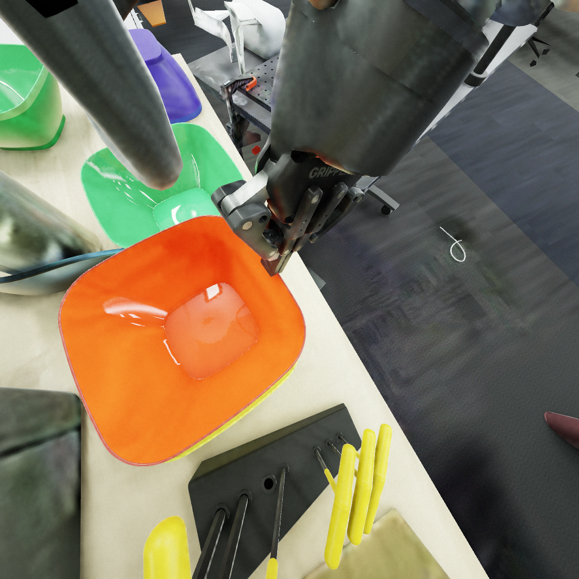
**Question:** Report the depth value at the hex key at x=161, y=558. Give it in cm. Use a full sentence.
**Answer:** The distance between the lens and the hex key at x=161, y=558 is 9 cm.

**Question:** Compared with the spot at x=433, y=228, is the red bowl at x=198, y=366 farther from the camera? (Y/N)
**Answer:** N

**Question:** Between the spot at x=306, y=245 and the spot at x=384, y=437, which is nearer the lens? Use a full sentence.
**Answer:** Of the spot at x=384, y=437 and the spot at x=306, y=245, the lower depth value goes to the spot at x=384, y=437.

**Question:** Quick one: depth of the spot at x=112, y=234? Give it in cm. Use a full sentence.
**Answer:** The depth of the spot at x=112, y=234 is 26 cm.

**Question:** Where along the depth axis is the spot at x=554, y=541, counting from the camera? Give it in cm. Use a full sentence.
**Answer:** The camera is separated from the spot at x=554, y=541 by 93 cm.

